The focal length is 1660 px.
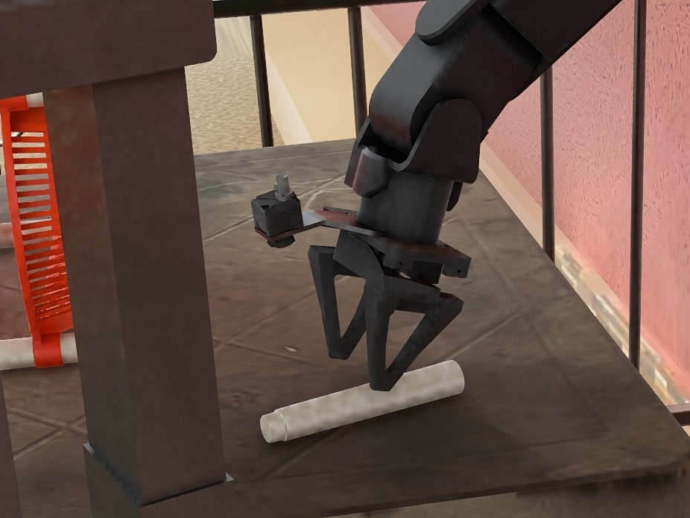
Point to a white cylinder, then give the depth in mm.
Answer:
(364, 408), 1121 mm

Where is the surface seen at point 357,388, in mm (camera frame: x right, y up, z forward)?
(8, -88, 1127)

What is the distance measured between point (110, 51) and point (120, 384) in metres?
0.153

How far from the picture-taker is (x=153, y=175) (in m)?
0.689

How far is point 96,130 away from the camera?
67.2 cm

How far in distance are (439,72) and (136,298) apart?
408mm

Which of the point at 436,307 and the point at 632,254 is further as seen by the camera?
the point at 632,254

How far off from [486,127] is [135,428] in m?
0.437

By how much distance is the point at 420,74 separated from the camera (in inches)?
42.10

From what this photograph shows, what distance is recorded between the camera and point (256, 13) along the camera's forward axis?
6.579 ft

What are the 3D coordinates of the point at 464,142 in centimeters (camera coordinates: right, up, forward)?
(7.7, 7.5, 106.8)

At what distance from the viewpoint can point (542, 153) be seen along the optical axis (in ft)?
7.013

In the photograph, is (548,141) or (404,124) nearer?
(404,124)

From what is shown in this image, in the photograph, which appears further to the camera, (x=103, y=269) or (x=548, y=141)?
(x=548, y=141)

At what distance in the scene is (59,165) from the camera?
73.1cm

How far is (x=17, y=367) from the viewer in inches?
49.21

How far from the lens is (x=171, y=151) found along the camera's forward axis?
27.14 inches

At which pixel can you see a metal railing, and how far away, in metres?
(296, 4), 2.009 metres

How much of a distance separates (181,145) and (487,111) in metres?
0.423
